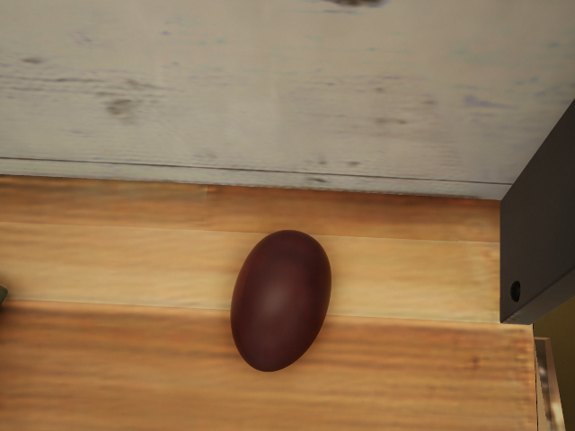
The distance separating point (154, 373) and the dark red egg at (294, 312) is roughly 51 mm.
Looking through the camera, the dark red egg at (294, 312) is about 219 mm away.
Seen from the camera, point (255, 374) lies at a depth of 226 mm.
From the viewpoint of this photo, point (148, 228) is 245 mm away.
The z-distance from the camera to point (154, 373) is 227 mm.
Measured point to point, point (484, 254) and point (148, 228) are 118 mm apart.
